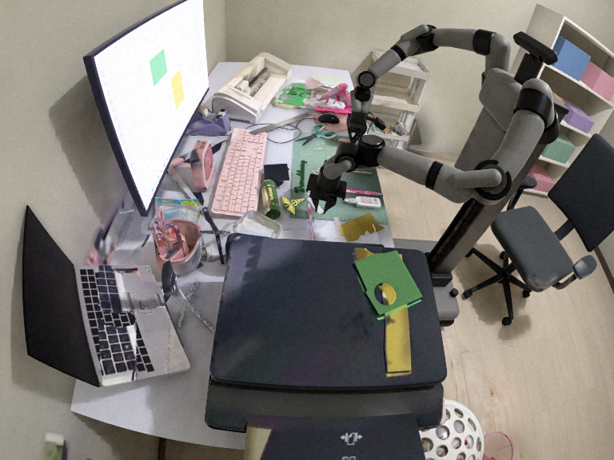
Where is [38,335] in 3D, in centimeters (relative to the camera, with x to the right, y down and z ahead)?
(-36.8, 14.5, 28.0)

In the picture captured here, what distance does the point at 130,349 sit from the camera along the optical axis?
48.9 centimetres

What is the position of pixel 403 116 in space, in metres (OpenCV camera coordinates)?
(0.729, -0.856, 2.096)

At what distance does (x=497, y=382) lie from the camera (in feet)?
4.190

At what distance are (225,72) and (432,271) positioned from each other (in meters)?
1.521

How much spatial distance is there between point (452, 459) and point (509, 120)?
1.010 meters

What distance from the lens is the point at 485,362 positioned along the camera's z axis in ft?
4.447

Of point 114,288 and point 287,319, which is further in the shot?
point 114,288

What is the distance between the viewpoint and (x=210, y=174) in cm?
92.4

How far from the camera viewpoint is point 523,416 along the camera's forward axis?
1.142m

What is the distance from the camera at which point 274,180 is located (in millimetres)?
912

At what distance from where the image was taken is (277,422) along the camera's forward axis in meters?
0.390

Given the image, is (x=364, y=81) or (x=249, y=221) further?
(x=364, y=81)

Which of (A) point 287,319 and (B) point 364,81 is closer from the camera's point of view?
(A) point 287,319

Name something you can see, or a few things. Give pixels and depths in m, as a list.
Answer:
- monitor (152, 99): 0.608 m
- laptop (122, 323): 0.519 m
- black office chair (538, 257): 1.247 m
- black printer (312, 341): 0.459 m

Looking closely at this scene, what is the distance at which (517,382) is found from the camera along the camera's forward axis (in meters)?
1.272

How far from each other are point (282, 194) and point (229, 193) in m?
0.164

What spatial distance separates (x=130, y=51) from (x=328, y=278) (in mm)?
600
